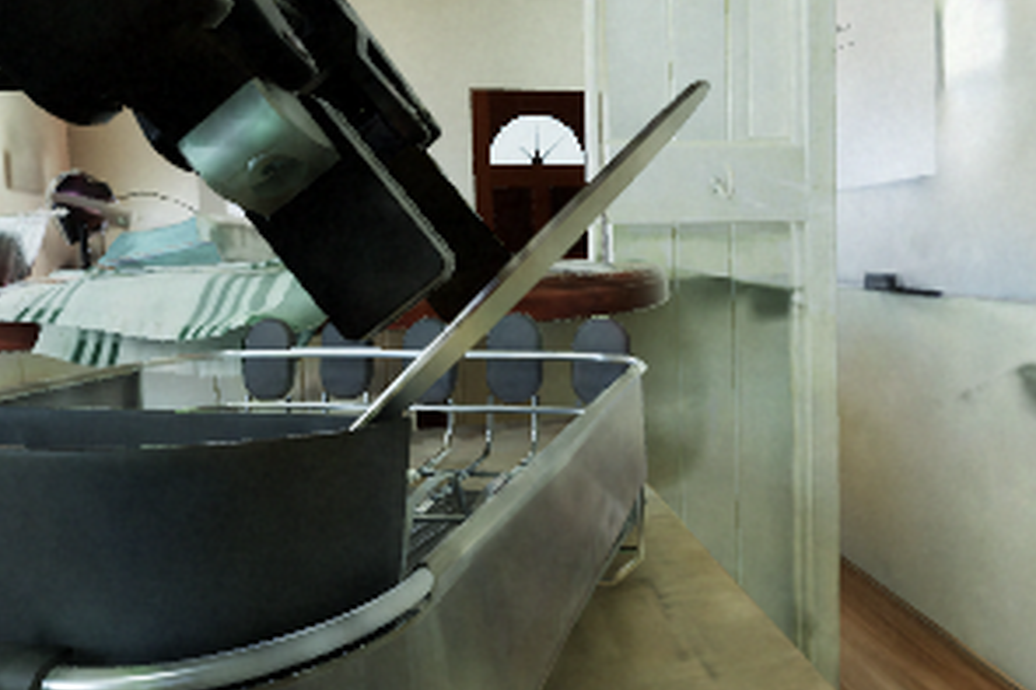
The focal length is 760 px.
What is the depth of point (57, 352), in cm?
55.0
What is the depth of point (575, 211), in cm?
15.5
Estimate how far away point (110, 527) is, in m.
0.128
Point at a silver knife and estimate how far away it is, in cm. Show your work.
Pixel: (649, 138)
Edges: (373, 423), (710, 85)
Size in the image = sqrt((710 - 373)^2 + (423 - 85)^2) = 477 px
Real size ≈ 10.1 cm
Distance from the camera = focal length * real size / size in the image = 760 * 10.1 / 477 = 16.1 cm
